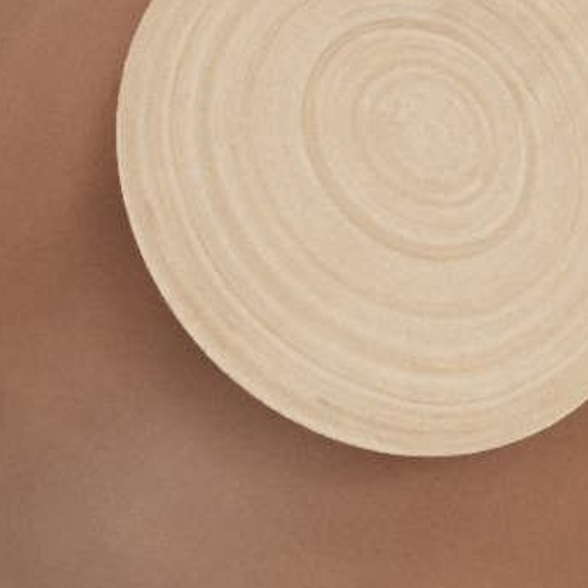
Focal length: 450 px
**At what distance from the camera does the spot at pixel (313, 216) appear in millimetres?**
201 millimeters.

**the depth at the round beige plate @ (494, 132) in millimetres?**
215 millimeters.

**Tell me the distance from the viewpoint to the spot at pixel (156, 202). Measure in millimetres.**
173 millimeters.

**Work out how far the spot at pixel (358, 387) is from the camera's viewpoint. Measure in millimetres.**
182 millimeters.

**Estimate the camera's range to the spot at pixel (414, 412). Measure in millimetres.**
181 millimeters.

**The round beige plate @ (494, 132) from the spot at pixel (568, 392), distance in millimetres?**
136 millimeters.

